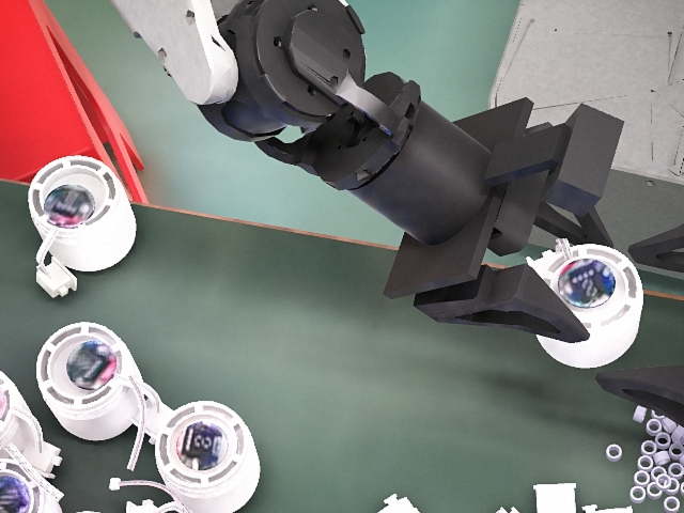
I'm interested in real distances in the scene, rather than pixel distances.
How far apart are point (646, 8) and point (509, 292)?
0.952m

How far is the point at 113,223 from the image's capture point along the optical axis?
44.41 inches

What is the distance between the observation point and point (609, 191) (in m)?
1.793

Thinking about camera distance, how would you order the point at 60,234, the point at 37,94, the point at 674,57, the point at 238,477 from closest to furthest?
the point at 238,477
the point at 60,234
the point at 37,94
the point at 674,57

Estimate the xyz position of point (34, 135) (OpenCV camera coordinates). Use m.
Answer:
(-0.248, -0.098, 1.562)

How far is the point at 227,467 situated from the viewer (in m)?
1.042

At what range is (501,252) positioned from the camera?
3.117 ft

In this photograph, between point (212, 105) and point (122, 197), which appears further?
point (122, 197)

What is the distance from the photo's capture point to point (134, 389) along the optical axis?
106.2 cm

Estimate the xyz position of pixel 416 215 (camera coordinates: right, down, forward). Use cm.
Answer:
(3.6, -2.0, 93.3)

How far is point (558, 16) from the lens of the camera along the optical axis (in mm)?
1833

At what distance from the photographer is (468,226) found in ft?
3.073

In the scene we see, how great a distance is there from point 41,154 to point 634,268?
0.679 m

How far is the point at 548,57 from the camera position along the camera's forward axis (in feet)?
5.947

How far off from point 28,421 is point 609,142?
0.375 metres

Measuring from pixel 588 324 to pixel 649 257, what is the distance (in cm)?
6.4

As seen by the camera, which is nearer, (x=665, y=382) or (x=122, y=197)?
(x=665, y=382)
